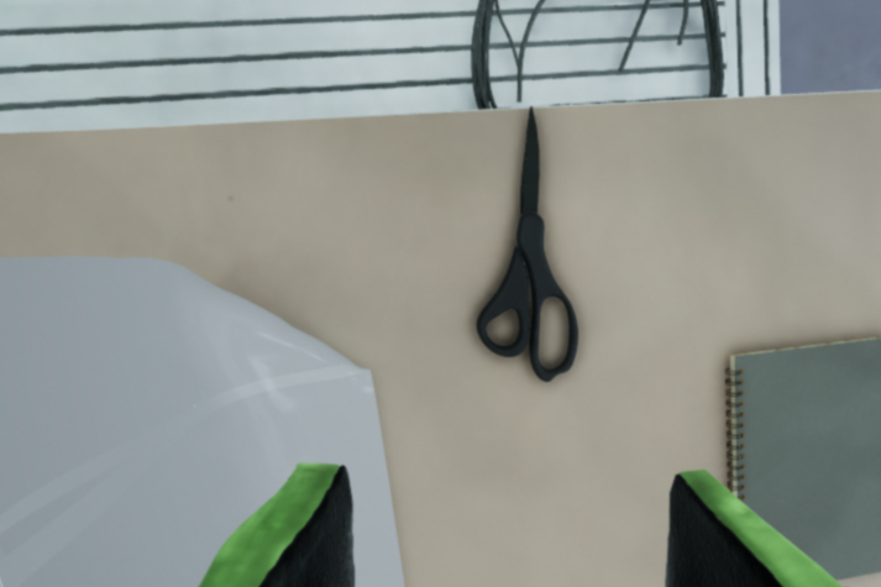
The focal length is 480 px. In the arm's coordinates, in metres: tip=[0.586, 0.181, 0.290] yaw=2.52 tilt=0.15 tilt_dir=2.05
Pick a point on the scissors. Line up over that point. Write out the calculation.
Scissors: at (530, 256)
Spot straight below the gripper: (451, 329)
Offset right in the image: about 0.057 m
Offset up in the image: about 0.053 m
Image right, in the arm's axes = (cos(yaw), sin(yaw)) = (cos(2.52), sin(2.52)) = (-0.813, 0.582)
Image up, in the arm's axes = (-sin(yaw), cos(yaw)) = (-0.582, -0.813)
Move = offset right * image right + offset up * image up = 0.057 * (-0.813, 0.582) + 0.053 * (-0.582, -0.813) = (-0.077, -0.010) m
Target = tip + move = (0.586, 0.181) + (-0.077, -0.010) = (0.509, 0.171) m
Distance to move = sqrt((-0.077)^2 + (-0.010)^2) = 0.078 m
Already lined up (within 0.02 m)? 0.078 >= 0.02, so no
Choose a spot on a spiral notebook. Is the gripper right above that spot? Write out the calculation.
Spiral notebook: at (790, 475)
Spot straight below the gripper: (451, 329)
Offset right in the image: about 0.276 m
Offset up in the image: about -0.124 m
Image right, in the arm's axes = (cos(yaw), sin(yaw)) = (cos(2.52), sin(2.52)) = (-0.813, 0.582)
Image up, in the arm's axes = (-sin(yaw), cos(yaw)) = (-0.582, -0.813)
Move = offset right * image right + offset up * image up = 0.276 * (-0.813, 0.582) + (-0.124) * (-0.582, -0.813) = (-0.152, 0.261) m
Target = tip + move = (0.586, 0.181) + (-0.152, 0.261) = (0.434, 0.442) m
Distance to move = sqrt((-0.152)^2 + 0.261^2) = 0.302 m
Lined up (within 0.02 m)? 0.302 >= 0.02, so no
